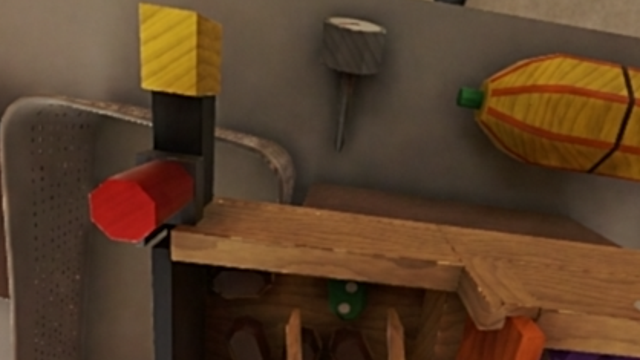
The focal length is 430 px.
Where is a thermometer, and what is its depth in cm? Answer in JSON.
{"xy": [342, 42], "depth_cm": 17.5}
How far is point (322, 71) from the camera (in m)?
0.205
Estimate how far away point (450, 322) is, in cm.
14.3
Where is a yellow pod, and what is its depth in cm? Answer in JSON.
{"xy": [577, 120], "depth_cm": 17.3}
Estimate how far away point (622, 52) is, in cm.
20.9
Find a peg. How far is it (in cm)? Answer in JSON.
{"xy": [111, 209], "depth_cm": 9.5}
